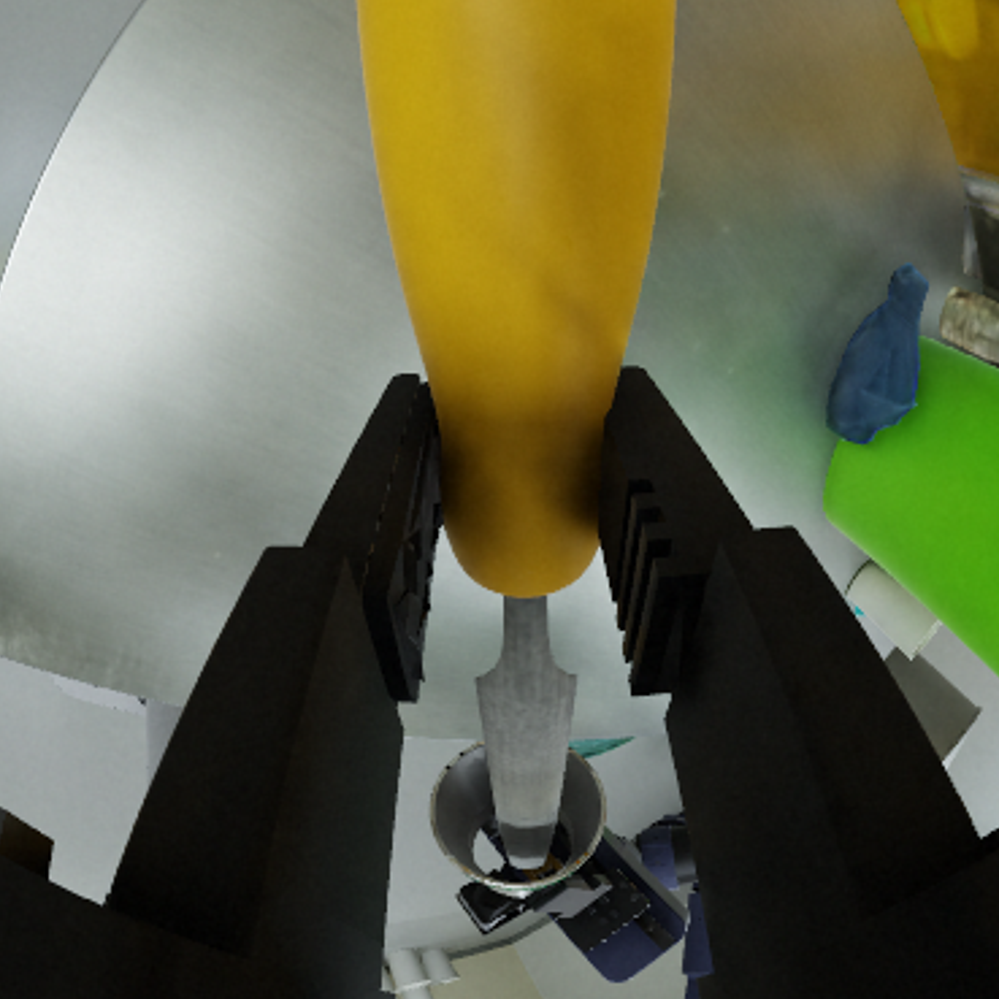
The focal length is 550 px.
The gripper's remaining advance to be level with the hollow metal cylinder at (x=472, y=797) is 1.7 cm.
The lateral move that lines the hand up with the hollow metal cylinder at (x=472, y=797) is 1.6 cm to the left.
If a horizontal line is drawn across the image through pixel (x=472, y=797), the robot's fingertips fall above it.
